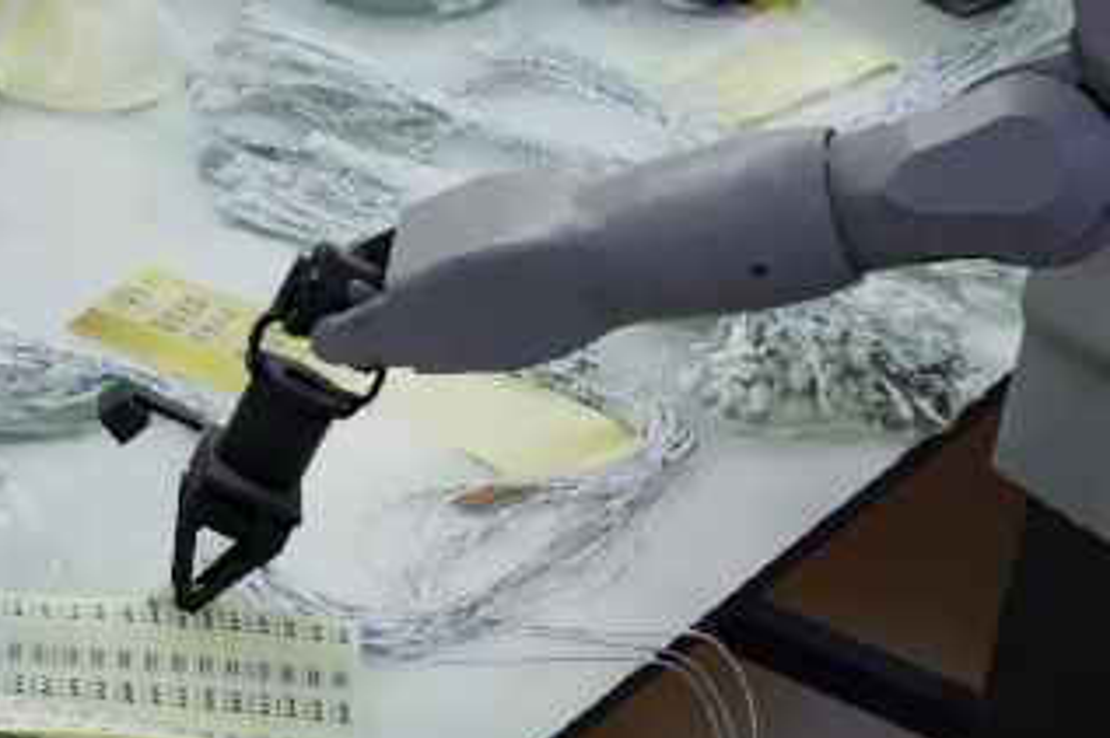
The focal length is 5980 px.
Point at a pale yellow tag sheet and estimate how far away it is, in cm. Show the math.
Position in the image: (253, 704)
Opposite edges: (0, 629), (360, 698)
Size in the image = sqrt((360 - 0)^2 + (698 - 629)^2) = 367 px
Physical size ≈ 22.7 cm
Depth = focal length * physical size / size in the image = 5980 * 22.7 / 367 = 369.9 cm
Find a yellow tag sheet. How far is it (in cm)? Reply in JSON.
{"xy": [183, 330], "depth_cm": 411.0}
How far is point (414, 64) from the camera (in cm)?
452.7
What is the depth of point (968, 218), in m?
3.466
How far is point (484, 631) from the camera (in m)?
3.824
